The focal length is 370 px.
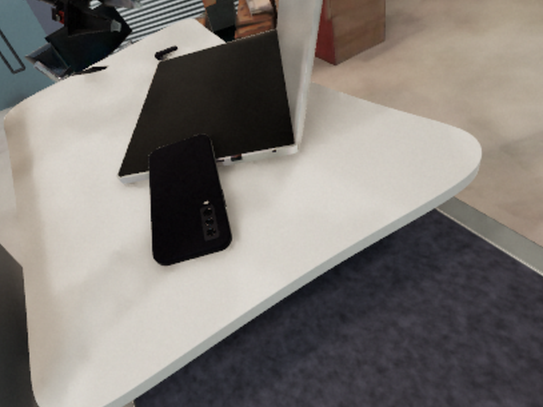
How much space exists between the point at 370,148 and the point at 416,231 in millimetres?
149

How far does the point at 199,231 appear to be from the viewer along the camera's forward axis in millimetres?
357

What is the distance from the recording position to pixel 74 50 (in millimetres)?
1394

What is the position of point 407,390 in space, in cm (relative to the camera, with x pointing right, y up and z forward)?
(11.7, -17.1, 39.9)

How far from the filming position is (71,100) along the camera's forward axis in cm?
66.4

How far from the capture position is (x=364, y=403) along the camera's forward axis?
394mm

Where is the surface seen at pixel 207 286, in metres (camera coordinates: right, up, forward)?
(-0.061, -0.073, 0.334)

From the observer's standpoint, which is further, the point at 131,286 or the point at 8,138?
the point at 8,138

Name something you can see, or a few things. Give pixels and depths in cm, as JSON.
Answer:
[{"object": "laptop", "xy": [187, 90], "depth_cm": 55.5}, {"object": "black phone", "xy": [172, 171], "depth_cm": 41.0}]

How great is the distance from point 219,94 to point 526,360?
436mm

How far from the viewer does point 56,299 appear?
347mm

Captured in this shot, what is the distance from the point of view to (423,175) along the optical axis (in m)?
0.382

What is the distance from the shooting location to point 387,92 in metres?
1.638

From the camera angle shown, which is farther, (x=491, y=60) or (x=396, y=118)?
(x=491, y=60)

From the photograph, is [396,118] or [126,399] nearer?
[126,399]

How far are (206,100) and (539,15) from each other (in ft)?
6.079

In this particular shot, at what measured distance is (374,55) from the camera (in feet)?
6.086

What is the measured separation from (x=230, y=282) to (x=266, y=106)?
0.246 m
